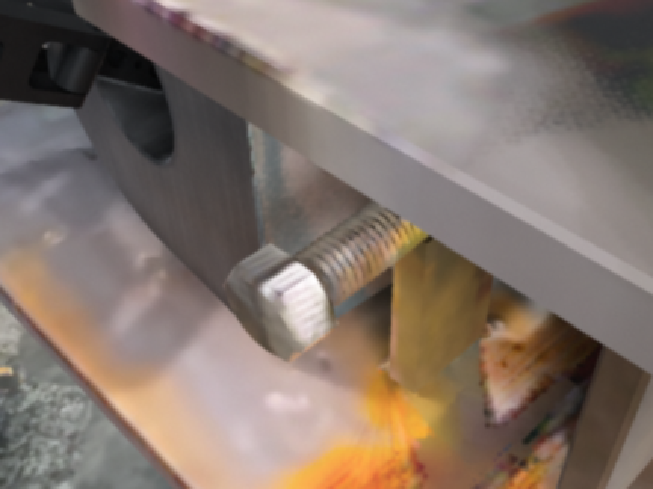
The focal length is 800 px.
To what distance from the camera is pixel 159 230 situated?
30.7cm

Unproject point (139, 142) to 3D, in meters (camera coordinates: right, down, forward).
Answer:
(-0.066, -0.036, 0.285)

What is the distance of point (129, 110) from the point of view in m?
0.290

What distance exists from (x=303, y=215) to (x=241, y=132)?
38mm

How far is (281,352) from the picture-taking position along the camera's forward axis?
182 mm

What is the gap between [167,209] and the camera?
28.8cm

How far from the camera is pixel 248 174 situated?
0.716 feet

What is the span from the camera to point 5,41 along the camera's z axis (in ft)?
0.687

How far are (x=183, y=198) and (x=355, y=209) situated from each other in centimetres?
5.9

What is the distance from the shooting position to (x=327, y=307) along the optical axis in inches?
6.94

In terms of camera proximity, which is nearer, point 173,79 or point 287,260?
point 287,260

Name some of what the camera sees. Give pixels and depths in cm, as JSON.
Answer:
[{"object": "threaded metal bolt", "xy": [375, 240], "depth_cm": 18.9}]

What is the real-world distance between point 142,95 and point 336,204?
0.095 meters

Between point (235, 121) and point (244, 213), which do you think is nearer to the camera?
point (235, 121)

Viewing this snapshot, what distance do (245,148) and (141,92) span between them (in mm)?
98

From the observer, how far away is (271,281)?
17.3 centimetres

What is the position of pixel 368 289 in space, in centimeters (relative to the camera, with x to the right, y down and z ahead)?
(1.5, 1.6, 28.2)

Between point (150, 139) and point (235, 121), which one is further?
point (150, 139)
